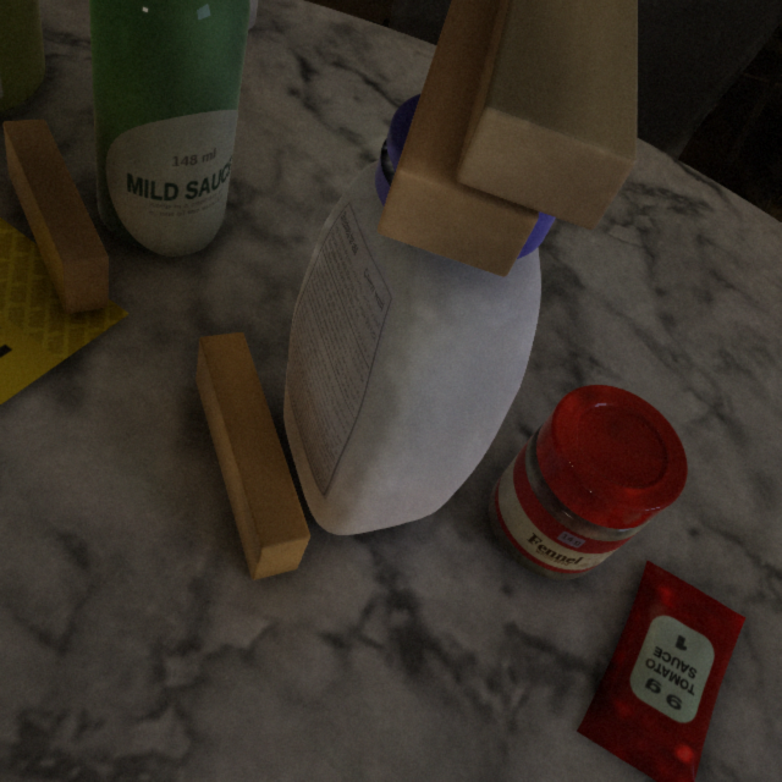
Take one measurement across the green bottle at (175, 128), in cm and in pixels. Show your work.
Actual span ≈ 4.7 cm
Edges: (94, 128), (235, 128)
Span in the image = 235 - 94 = 141 px
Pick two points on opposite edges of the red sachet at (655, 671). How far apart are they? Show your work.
Actual span ≈ 3.5 cm
Edges: (613, 654), (717, 697)
Span in the image = √((717 - 613)² + (697 - 654)²) = 113 px
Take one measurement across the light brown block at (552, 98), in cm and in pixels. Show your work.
Actual span ≈ 2.6 cm
Edges: (480, 80), (636, 120)
Span in the image = √((636 - 480)² + (120 - 80)²) = 161 px
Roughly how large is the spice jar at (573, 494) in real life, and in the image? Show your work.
Actual span ≈ 6.7 cm
Edges: (511, 557), (657, 410)
Span in the image = √((657 - 511)² + (557 - 410)²) = 207 px
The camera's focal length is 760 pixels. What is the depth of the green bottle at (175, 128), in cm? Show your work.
Distance from the camera = focal length · actual span / span in the image = 760 · 4.7 / 141 = 25.3 cm
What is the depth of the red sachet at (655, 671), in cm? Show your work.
Distance from the camera = focal length · actual span / span in the image = 760 · 3.5 / 113 = 23.5 cm
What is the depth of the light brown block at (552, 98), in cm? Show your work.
Distance from the camera = focal length · actual span / span in the image = 760 · 2.6 / 161 = 12.3 cm
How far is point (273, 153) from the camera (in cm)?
34.4
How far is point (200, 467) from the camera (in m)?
0.25
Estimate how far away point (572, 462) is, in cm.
21.7
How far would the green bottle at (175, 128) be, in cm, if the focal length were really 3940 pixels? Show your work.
Distance from the camera = focal length · actual span / span in the image = 3940 · 4.7 / 141 = 131.3 cm
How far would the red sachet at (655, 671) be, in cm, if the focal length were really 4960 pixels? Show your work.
Distance from the camera = focal length · actual span / span in the image = 4960 · 3.5 / 113 = 153.6 cm
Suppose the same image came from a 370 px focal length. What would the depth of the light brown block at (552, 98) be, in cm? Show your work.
Distance from the camera = focal length · actual span / span in the image = 370 · 2.6 / 161 = 6.0 cm
